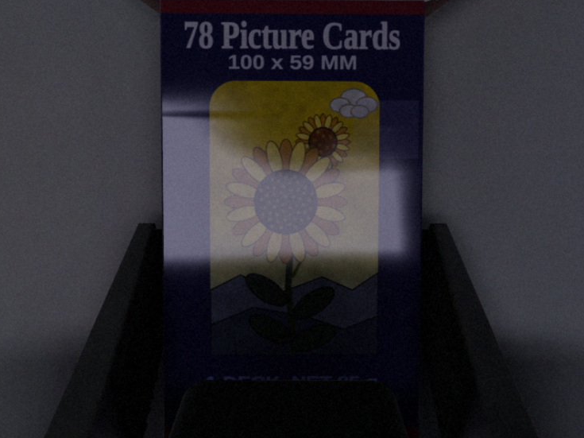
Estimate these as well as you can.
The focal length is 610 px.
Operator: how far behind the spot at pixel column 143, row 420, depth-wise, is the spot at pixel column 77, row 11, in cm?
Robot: 4.0 cm
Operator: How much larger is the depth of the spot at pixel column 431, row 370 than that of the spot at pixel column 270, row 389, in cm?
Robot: 6.9 cm
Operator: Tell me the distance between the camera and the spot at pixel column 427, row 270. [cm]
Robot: 13.9 cm
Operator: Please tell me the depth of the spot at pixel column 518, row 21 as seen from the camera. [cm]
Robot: 16.7 cm
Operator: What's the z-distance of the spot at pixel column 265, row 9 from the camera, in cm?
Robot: 13.5 cm
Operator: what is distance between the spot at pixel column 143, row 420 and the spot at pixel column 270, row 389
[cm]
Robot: 7.2 cm
